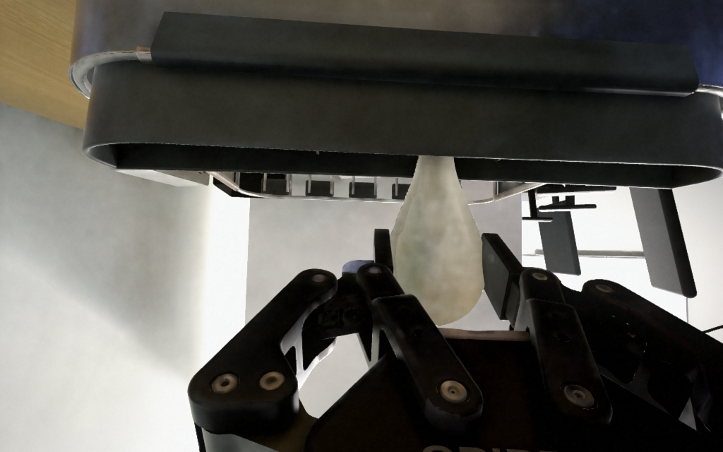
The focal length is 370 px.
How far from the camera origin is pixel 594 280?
123 mm

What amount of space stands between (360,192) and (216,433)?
44.5 cm

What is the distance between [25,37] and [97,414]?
2.214 feet

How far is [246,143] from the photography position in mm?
138

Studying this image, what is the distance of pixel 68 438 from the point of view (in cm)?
64.9

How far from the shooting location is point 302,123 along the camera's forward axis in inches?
5.54

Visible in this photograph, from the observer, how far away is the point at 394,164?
19.4 centimetres

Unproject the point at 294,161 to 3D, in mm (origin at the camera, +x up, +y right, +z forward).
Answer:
(34, -35, 190)

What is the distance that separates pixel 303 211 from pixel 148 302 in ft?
1.374

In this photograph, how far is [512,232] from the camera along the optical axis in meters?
0.857

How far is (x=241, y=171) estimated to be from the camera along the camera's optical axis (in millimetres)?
188

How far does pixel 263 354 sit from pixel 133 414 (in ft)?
2.986

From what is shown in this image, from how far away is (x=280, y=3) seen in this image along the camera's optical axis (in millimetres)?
140

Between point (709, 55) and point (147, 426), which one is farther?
point (147, 426)

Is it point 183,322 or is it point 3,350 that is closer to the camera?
point 3,350

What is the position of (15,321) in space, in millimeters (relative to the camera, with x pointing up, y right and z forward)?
(-149, -539, 571)

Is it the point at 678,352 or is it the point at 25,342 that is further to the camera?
the point at 25,342
